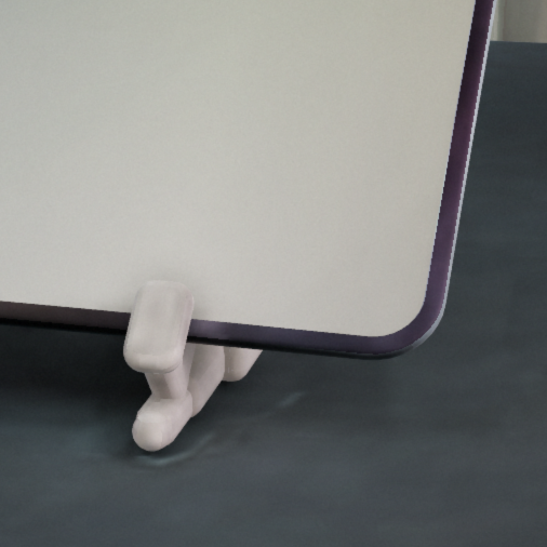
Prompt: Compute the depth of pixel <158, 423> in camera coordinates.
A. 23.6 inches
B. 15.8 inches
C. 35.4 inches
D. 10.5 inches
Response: A.

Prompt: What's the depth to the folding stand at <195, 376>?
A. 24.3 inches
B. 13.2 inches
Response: A.

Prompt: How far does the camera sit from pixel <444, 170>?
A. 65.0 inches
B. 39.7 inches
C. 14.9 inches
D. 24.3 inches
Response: D.

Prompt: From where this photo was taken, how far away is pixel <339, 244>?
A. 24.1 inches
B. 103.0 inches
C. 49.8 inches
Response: A.

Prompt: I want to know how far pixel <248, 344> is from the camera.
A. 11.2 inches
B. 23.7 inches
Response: B.

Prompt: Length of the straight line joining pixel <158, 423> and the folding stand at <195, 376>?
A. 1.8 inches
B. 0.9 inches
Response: B.

